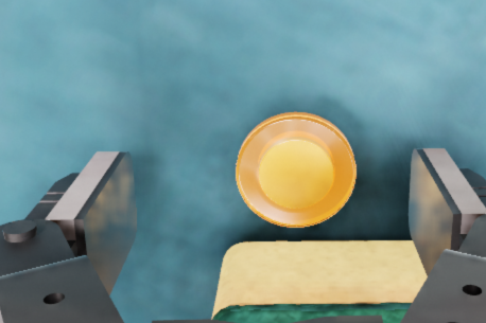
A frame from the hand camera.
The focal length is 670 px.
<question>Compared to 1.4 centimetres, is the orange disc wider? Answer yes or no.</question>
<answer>Yes</answer>
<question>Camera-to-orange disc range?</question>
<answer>15.9 centimetres</answer>
